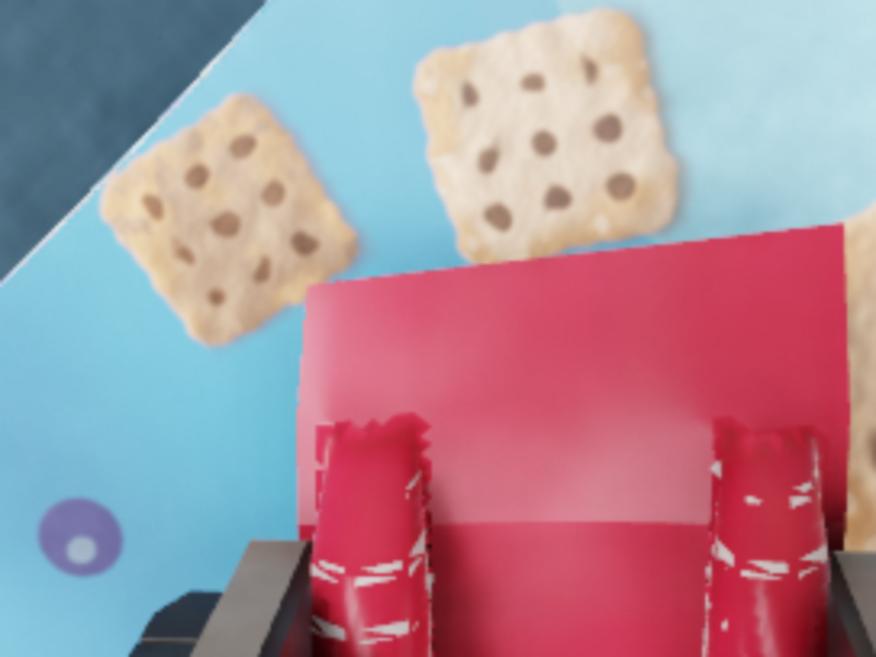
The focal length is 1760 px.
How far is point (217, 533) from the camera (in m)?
0.186
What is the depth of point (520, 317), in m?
0.154
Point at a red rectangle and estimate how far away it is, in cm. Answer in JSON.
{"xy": [578, 642], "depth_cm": 15.9}
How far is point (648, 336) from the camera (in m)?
0.153
